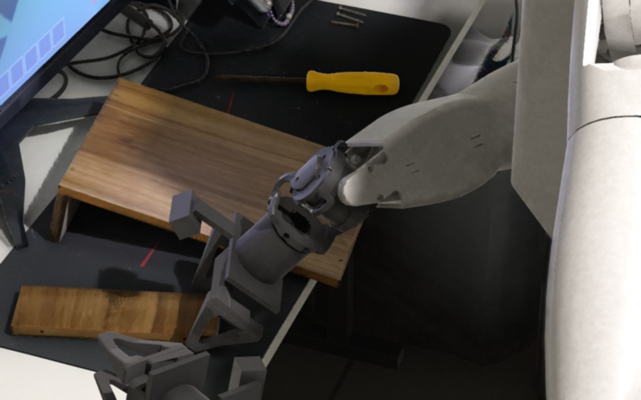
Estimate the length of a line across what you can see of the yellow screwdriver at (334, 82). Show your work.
True size ≈ 20.1 cm
Edge pixels: (226, 80), (399, 84)
Size in pixels = sqrt((399 - 226)^2 + (84 - 80)^2) = 173 px
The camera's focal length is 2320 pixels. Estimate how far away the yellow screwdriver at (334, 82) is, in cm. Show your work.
Depth = focal length * true size / size in pixels = 2320 * 20.1 / 173 = 269.5 cm
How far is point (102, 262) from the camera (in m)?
2.431
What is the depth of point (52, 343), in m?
2.328
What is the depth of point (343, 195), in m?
2.189
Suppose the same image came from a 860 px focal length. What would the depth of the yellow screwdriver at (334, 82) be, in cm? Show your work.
Depth = focal length * true size / size in pixels = 860 * 20.1 / 173 = 99.9 cm
